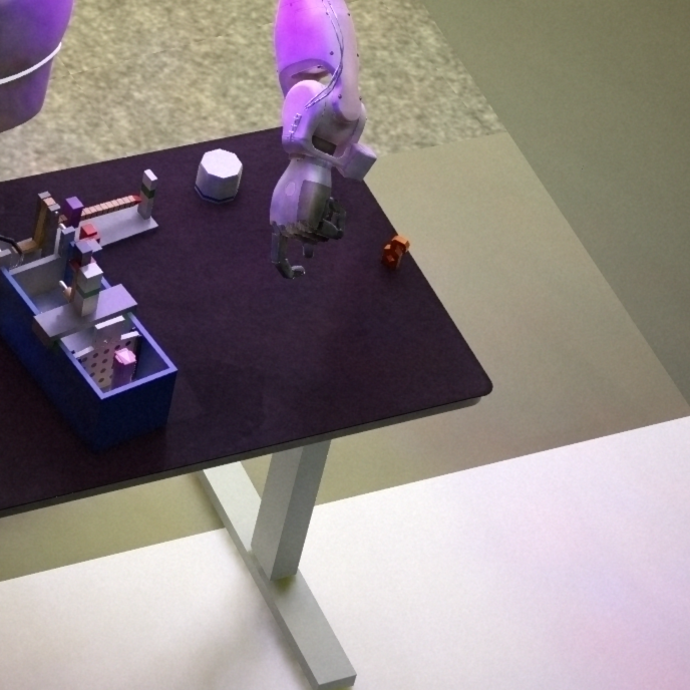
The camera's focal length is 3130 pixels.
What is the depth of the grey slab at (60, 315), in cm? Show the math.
True size ≈ 11.9 cm
Edge pixels: (37, 335), (101, 282)
Apparent size = √((101 - 37)² + (335 - 282)²) = 83 px
Distance = focal length × true size / apparent size = 3130 × 11.9 / 83 = 448.8 cm
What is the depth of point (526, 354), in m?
5.691
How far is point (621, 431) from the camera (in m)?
5.598
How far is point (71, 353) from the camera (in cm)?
434.4
